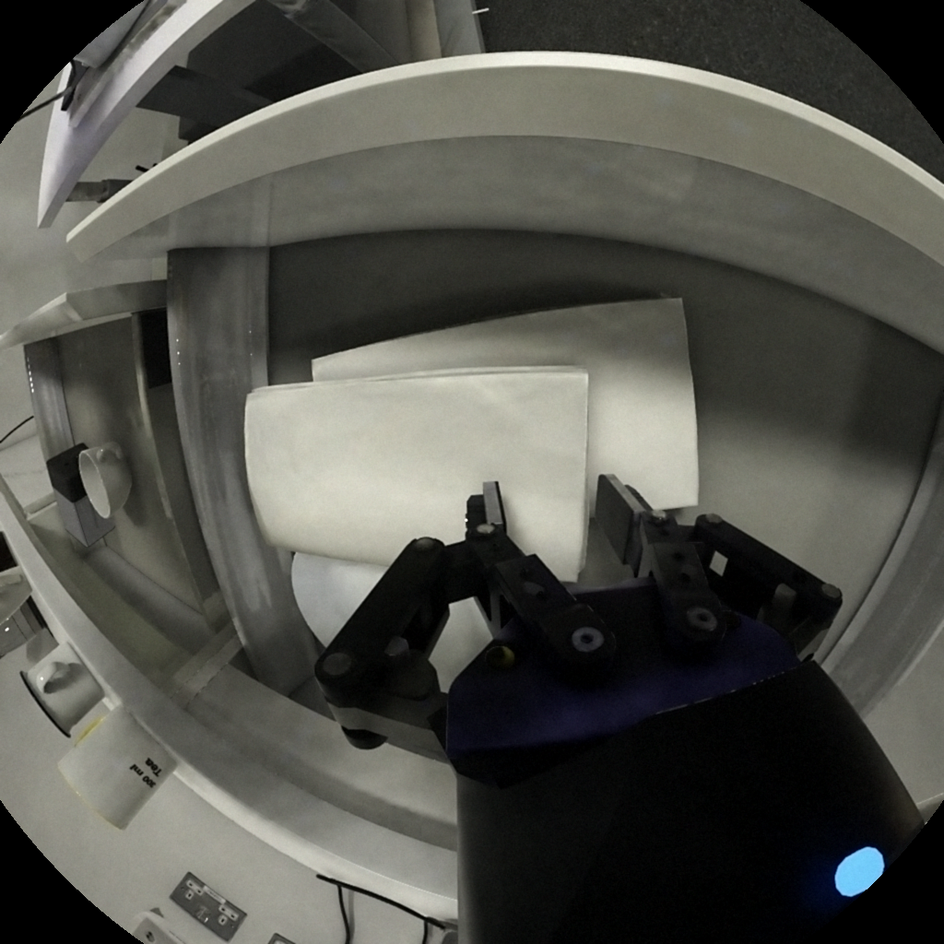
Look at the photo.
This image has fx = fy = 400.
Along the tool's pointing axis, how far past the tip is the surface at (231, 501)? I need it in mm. About 88 millimeters.
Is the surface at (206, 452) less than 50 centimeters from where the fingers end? Yep.
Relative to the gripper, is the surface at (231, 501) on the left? Yep.
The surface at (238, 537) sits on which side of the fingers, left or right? Easy: left.
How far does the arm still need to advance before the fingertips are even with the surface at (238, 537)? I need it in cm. That'd be 8.8 centimeters.
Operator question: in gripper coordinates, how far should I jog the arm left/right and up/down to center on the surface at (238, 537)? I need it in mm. Move 216 millimeters left and 79 millimeters down.
